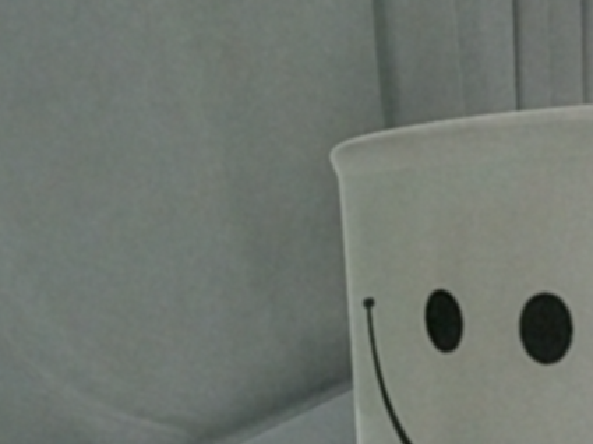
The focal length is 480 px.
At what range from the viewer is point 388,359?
76mm

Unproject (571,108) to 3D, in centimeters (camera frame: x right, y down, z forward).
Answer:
(3.3, -1.4, 5.1)

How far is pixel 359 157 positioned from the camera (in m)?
0.077

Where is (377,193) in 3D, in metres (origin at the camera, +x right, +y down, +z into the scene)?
(0.014, -0.004, 0.075)

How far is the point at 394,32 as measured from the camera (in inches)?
8.13

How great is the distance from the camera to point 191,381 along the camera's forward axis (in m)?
0.147

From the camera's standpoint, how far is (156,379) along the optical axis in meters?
0.142

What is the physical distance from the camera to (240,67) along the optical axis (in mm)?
160

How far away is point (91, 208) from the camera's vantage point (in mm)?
134

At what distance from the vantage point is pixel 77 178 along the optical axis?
0.133m

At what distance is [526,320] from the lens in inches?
2.22

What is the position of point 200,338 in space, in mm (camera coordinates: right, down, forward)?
(-25, 35, 149)
